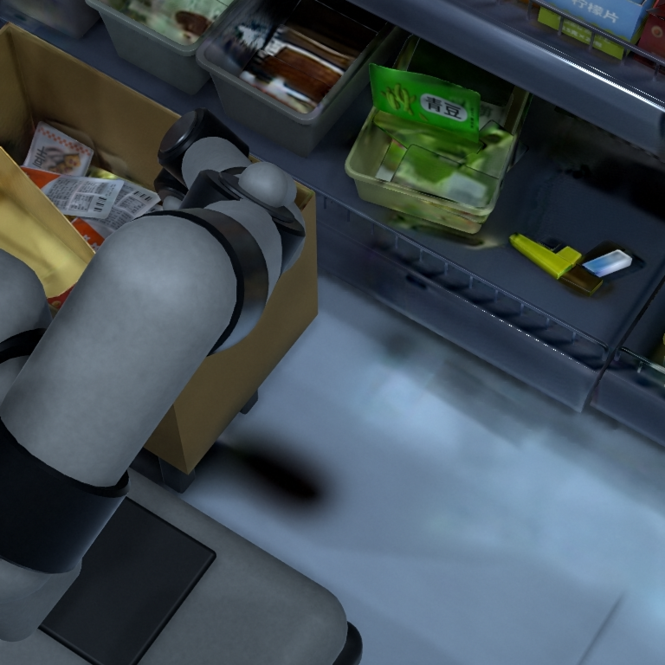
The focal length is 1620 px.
**Question:** Which one is more distant from the lens: point column 46, row 130 or point column 238, row 194?
**Answer:** point column 46, row 130

**Question:** How far from the green packet seen at column 458, row 115 is point column 187, row 26 (centimetres)?
**Answer:** 34 cm

**Question:** I'd like to know the distance between point column 46, row 130 and point column 238, row 194. In centimetres, please.
**Answer:** 65 cm

**Question:** The green packet seen at column 458, row 115 is how far from the camera (centimetres)?
**Answer:** 171 cm

**Question:** Now determine: point column 168, row 658 or point column 389, row 125, which is farther from the camera?
**Answer:** point column 389, row 125

